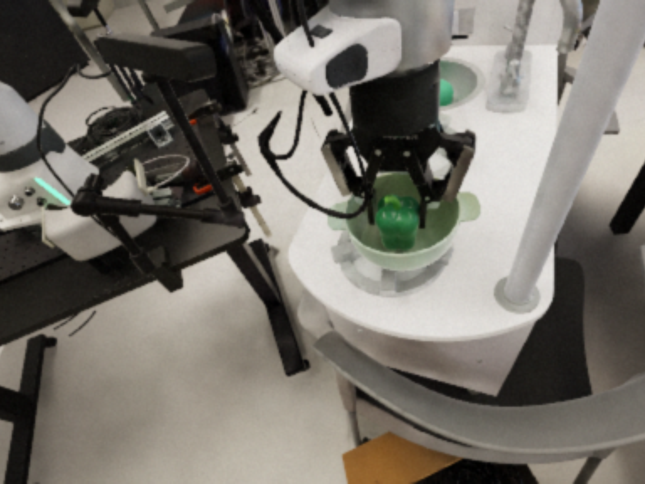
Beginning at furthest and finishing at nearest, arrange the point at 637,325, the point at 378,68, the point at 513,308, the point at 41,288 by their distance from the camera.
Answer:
the point at 637,325 > the point at 41,288 > the point at 513,308 > the point at 378,68

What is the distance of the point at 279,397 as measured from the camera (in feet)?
4.210

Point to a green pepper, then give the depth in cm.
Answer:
(395, 222), 39.0 cm

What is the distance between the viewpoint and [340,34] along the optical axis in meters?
0.251

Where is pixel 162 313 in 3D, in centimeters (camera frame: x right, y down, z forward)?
(-66.4, 29.5, 159.6)

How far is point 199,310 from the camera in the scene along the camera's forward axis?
156.6 centimetres

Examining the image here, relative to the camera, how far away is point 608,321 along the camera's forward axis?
47.32 inches

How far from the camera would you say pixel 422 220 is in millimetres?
399

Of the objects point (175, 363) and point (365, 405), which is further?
point (175, 363)

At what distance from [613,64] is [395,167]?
185 millimetres

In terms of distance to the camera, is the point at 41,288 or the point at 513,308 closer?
the point at 513,308

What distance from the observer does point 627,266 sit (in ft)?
4.244

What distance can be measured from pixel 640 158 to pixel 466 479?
1.470m

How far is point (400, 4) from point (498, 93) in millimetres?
418

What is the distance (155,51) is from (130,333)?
1.448m

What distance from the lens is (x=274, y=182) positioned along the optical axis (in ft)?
6.341

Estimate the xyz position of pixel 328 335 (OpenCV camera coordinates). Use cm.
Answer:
(0.8, 14.0, 57.8)

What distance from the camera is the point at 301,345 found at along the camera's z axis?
1378 millimetres
